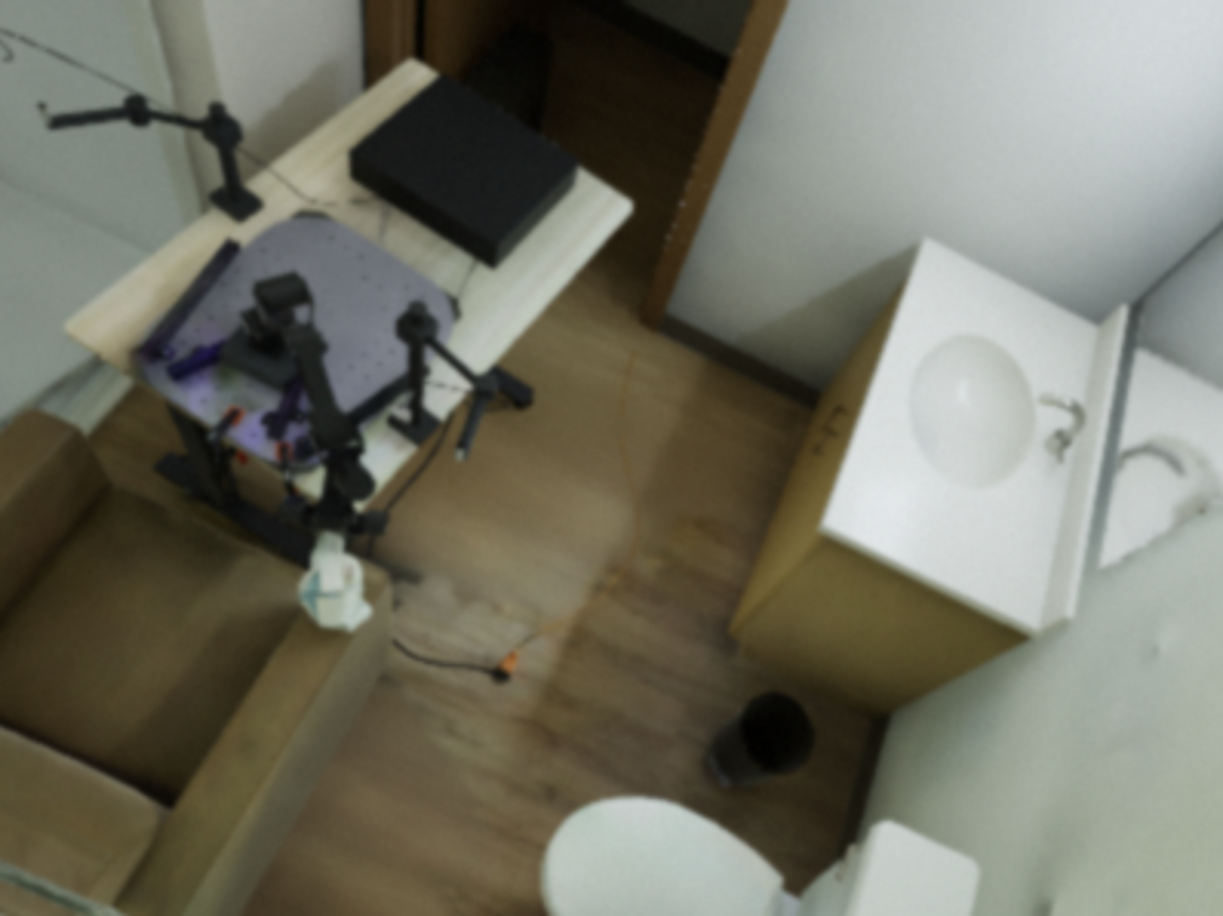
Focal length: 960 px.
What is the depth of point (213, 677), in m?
1.93
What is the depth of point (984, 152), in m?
2.26
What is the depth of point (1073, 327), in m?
2.52
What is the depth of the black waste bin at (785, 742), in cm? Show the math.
True size ≈ 22.0 cm
Opposite edges: (747, 704), (771, 777)
Size in pixels = √((771 - 747)² + (777 - 704)²) = 77 px
Depth = focal length × true size / size in pixels = 960 × 22.0 / 77 = 274.3 cm
